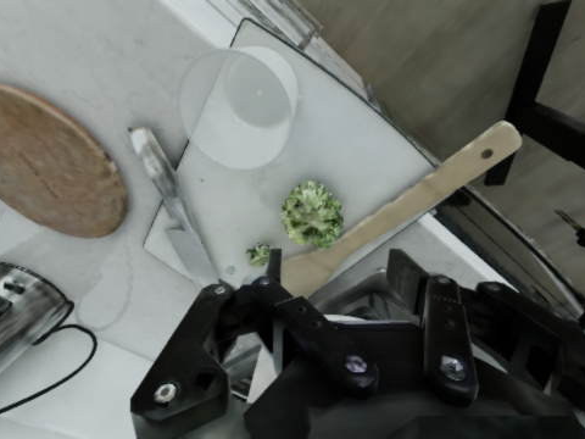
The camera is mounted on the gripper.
Q: How far forward must the end effector still travel before its fingertips come level with the oven door near (x=472, y=192) (m)?
A: 0.31
Q: how far left-right is the round trivet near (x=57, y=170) relative to the hand
(Unit: m) Positive means left.
A: +0.27
Q: Current distance from fingertips to the translucent cup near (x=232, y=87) (m)?
A: 0.15
Q: need the TCP aimed at the round trivet, camera frame up or down?
A: up
Q: Ignoring left-right and up-down, how far ahead of the fingers along the gripper's axis is the green vegetable near (x=307, y=199) (m)?
A: 0.06
